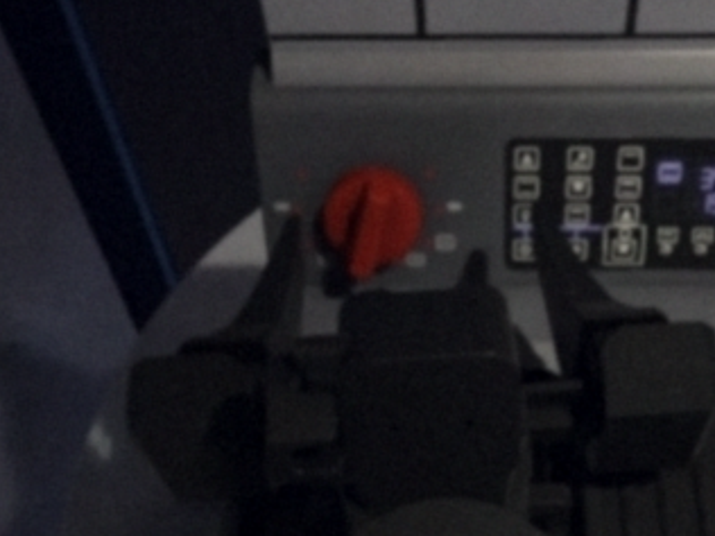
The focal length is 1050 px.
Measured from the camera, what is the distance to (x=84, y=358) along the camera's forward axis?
5.379 ft

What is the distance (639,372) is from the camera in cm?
31.6

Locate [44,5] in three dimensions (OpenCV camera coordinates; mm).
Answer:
(-410, -345, 1474)

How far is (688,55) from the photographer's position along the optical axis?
40.1 cm

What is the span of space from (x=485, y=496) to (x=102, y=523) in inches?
22.42

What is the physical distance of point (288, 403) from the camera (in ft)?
0.894

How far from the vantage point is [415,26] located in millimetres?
405

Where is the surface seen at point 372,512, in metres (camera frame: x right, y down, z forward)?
(0.004, 0.069, 0.296)

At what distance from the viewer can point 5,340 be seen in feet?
4.590

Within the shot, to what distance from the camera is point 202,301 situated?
0.928 meters

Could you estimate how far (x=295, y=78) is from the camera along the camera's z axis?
0.422 metres

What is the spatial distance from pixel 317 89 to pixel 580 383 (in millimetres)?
165

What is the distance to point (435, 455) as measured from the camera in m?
0.283

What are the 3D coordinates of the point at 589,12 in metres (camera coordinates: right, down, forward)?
(0.087, -0.095, 0.393)
